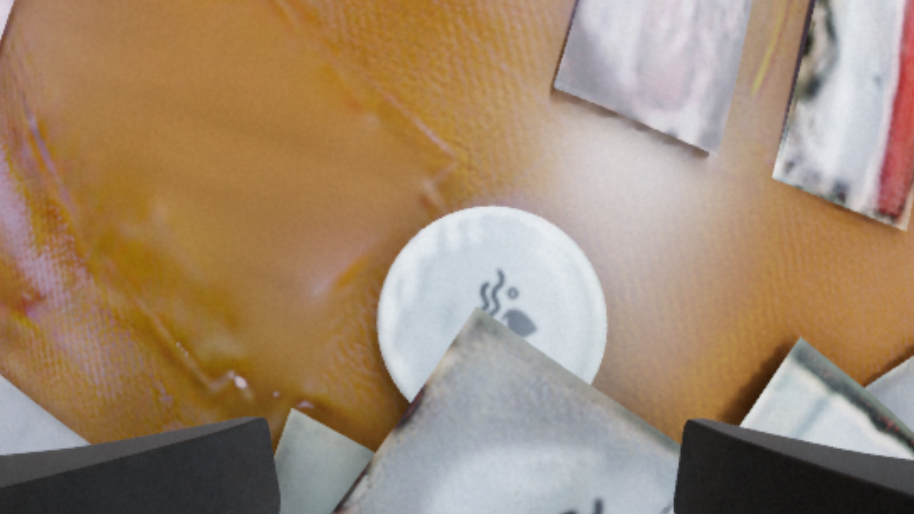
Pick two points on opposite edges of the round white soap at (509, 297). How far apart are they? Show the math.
Actual span ≈ 4.1 cm
Opposite edges: (378, 311), (601, 288)
Span in pixels = √((601 − 378)² + (311 − 288)²) = 224 px
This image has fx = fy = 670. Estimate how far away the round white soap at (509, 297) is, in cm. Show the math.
Distance = focal length × actual span / span in pixels = 670 × 4.1 / 224 = 12.3 cm
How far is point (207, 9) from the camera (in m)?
0.13
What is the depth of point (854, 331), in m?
0.13
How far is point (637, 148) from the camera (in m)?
0.13
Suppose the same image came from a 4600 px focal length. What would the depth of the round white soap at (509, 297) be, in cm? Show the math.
Distance = focal length × actual span / span in pixels = 4600 × 4.1 / 224 = 84.2 cm
